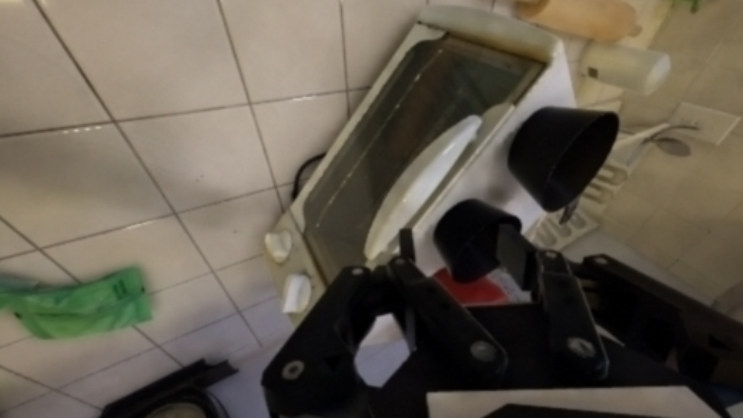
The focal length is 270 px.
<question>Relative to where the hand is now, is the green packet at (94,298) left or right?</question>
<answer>Left</answer>
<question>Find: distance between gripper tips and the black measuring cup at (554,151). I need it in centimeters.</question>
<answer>~10.2 centimeters</answer>
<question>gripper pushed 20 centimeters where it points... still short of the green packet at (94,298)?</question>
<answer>No</answer>
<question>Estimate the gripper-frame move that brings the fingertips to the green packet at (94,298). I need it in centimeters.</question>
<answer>37.0 centimeters to the left / 12.0 centimeters down / 10.7 centimeters forward</answer>
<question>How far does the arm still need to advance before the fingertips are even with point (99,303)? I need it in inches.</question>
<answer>~4.2 inches</answer>
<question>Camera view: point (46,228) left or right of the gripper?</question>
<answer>Left</answer>
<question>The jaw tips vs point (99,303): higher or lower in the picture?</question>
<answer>Higher</answer>
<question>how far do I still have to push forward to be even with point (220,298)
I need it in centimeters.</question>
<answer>~20.7 centimeters</answer>
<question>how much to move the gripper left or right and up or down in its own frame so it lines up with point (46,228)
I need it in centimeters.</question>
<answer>37.4 centimeters to the left / 3.2 centimeters down</answer>
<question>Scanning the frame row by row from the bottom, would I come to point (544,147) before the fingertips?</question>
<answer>No</answer>
